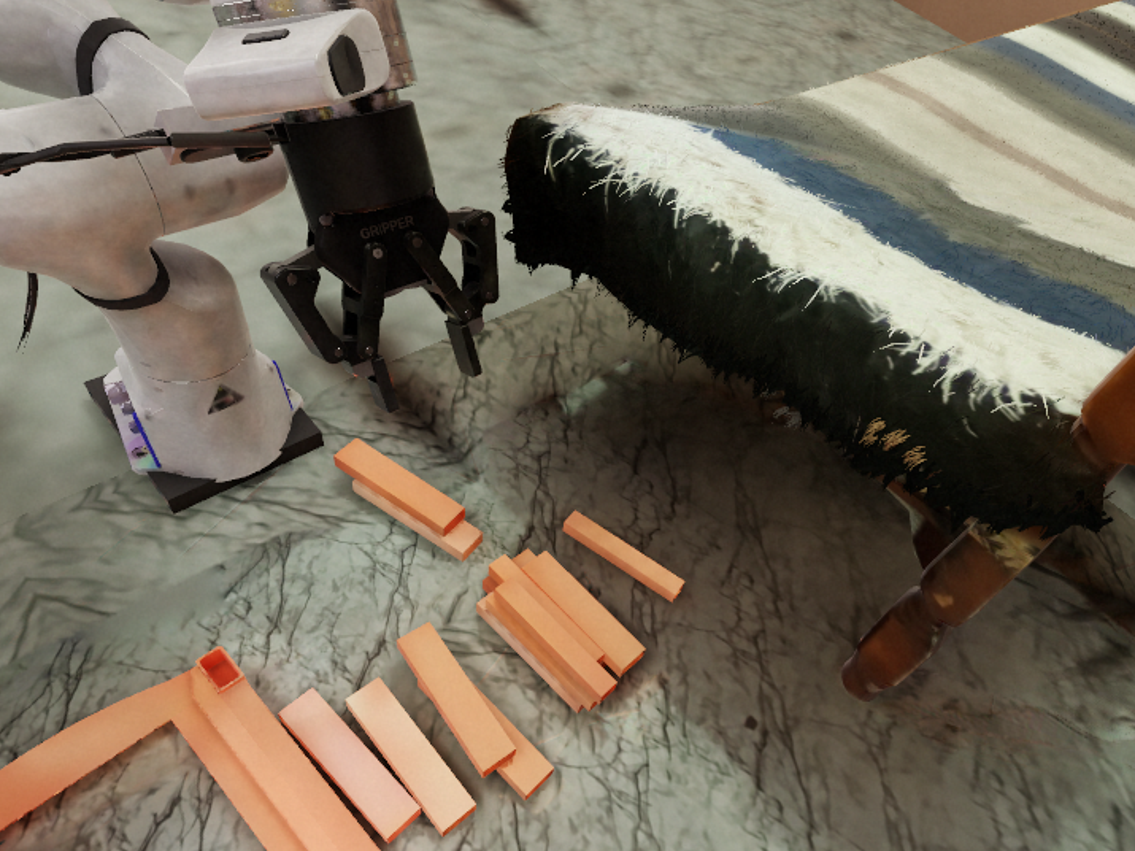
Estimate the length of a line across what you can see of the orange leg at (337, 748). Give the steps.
Actual size ~ 16.0 cm
Edges: (295, 700), (406, 827)
Size in the image = sqrt((406 - 295)**2 + (827 - 700)**2) = 169 px
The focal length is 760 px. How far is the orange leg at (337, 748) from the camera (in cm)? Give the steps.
Distance = focal length * actual size / size in the image = 760 * 16.0 / 169 = 72.0 cm
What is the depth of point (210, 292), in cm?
69.8
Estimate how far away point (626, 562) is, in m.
0.886
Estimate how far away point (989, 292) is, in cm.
66.9
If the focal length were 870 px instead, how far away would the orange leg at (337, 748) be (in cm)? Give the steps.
Distance = focal length * actual size / size in the image = 870 * 16.0 / 169 = 82.4 cm
